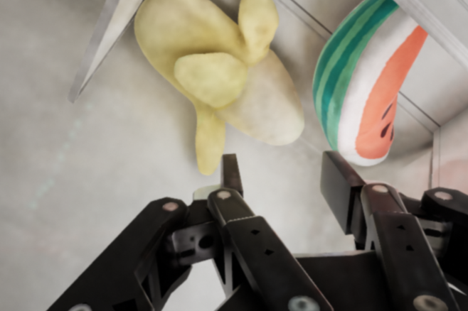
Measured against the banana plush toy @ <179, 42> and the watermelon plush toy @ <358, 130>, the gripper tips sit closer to the watermelon plush toy.
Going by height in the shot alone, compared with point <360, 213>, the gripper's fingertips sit higher.
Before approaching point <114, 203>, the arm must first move 88 millimeters left and 37 millimeters down.
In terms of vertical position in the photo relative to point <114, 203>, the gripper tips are further up.
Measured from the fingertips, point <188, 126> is 102 millimeters away.
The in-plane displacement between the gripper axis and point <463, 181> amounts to 110 millimeters right and 19 millimeters down.
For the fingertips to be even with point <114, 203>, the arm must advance 32 millimeters.
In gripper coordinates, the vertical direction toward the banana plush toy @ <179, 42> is up.
